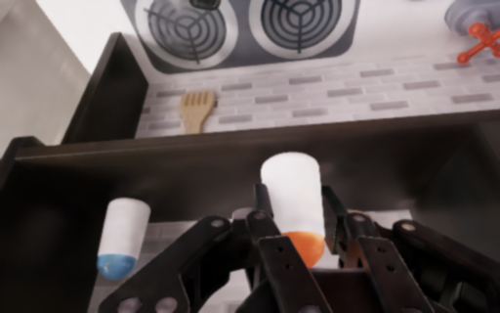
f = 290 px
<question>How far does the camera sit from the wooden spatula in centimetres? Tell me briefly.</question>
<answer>Its depth is about 36.2 centimetres.</answer>
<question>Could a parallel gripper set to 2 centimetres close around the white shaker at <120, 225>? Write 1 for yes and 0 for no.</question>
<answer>0</answer>
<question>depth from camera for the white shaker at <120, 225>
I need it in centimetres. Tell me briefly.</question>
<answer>22.8 centimetres.</answer>
